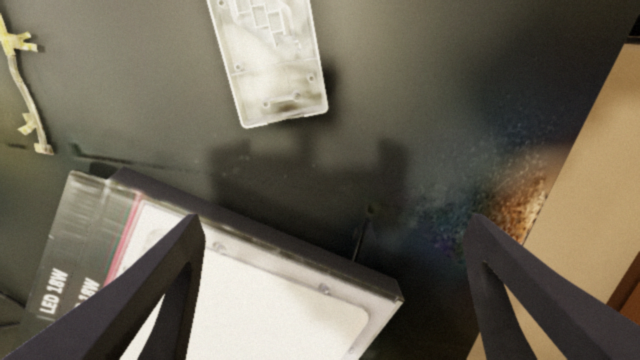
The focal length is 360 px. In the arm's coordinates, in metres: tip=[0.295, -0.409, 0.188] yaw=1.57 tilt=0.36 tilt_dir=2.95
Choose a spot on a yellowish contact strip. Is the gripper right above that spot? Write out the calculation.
Yellowish contact strip: pixel (44, 147)
Spot straight below the gripper: (312, 118)
Gap right in the image ~ -0.188 m
Gap up in the image ~ -0.015 m
Image right, in the arm's axes = (cos(yaw), sin(yaw)) = (cos(1.57), sin(1.57)) = (0.001, 1.000)
Image up, in the arm's axes = (-sin(yaw), cos(yaw)) = (-1.000, 0.001)
Move = gap right * image right + gap up * image up = -0.188 * (0.001, 1.000) + (-0.015) * (-1.000, 0.001) = (0.015, -0.188) m
New position = tip + move = (0.295, -0.409) + (0.015, -0.188) = (0.310, -0.597) m
Length of the move = sqrt(0.015**2 + (-0.188)**2) = 0.189 m
Lined up (within 0.02 m)? 0.189 >= 0.02, so no
